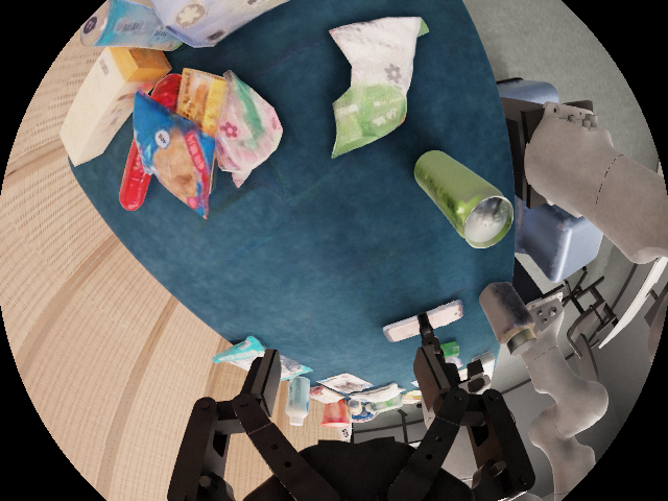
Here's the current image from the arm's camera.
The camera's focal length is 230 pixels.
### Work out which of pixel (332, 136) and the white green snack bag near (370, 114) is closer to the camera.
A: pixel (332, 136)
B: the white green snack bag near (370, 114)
B

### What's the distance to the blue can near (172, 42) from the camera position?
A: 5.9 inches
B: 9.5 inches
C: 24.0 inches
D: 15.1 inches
A

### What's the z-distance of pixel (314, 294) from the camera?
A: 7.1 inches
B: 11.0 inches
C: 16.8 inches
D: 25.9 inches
C

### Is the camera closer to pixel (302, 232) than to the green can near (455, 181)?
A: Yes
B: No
B

